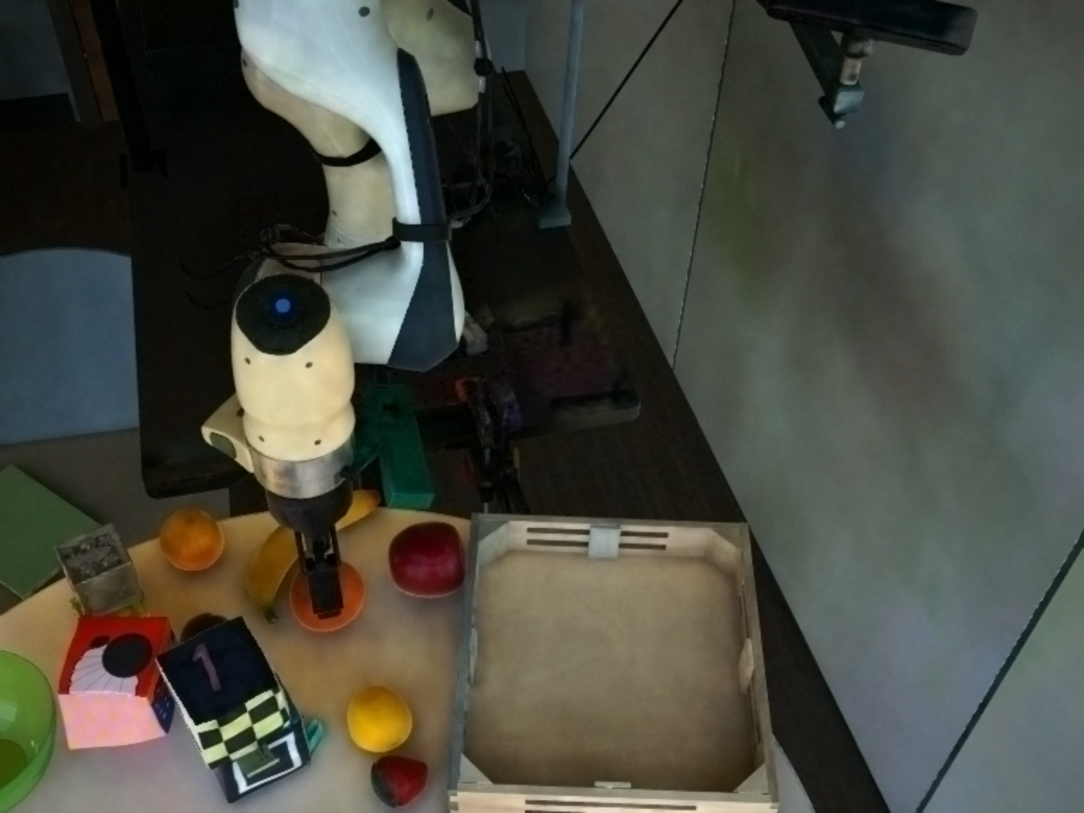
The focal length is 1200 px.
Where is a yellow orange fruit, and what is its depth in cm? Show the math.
Location: (191, 544)
Opposite edges: (169, 517), (214, 562)
Apparent size = √((214 - 169)² + (562 - 517)²) = 64 px
True size ≈ 6.3 cm
Distance from the camera = focal length × true size / apparent size = 1200 × 6.3 / 64 = 118.1 cm
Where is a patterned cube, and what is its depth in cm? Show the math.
Location: (242, 709)
Opposite edges: (198, 633), (265, 767)
Apparent size = √((265 - 198)² + (767 - 633)²) = 150 px
True size ≈ 12.5 cm
Distance from the camera = focal length × true size / apparent size = 1200 × 12.5 / 150 = 100.0 cm
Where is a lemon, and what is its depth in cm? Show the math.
Location: (367, 727)
Opposite edges: (368, 687), (389, 750)
Apparent size = √((389 - 368)² + (750 - 687)²) = 66 px
True size ≈ 5.8 cm
Distance from the camera = focal length × true size / apparent size = 1200 × 5.8 / 66 = 105.5 cm
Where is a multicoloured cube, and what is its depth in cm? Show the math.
Location: (134, 705)
Opposite edges: (117, 745), (119, 617)
Apparent size = √((119 - 117)² + (745 - 617)²) = 128 px
True size ≈ 10.7 cm
Distance from the camera = focal length × true size / apparent size = 1200 × 10.7 / 128 = 100.3 cm
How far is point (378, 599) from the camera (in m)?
1.208
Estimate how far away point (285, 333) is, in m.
0.886
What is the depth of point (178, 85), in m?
1.851
